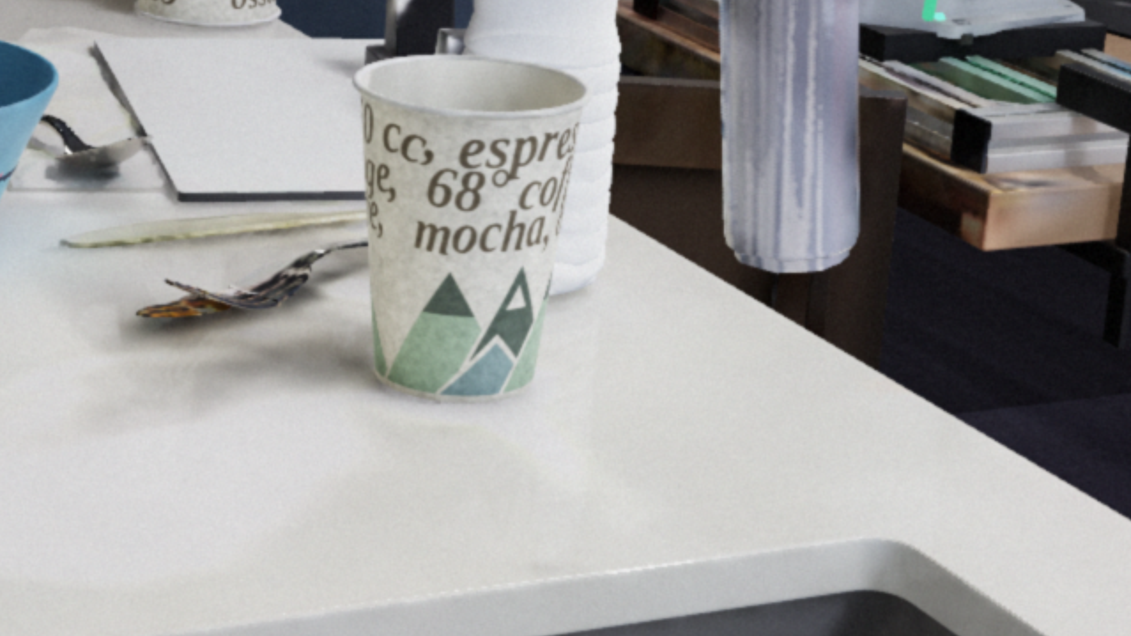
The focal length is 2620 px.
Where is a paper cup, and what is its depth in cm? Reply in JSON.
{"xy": [510, 140], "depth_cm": 93.3}
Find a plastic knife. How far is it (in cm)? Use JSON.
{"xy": [91, 241], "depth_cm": 112.5}
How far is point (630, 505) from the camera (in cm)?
88.3
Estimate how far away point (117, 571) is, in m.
0.811
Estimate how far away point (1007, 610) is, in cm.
81.9
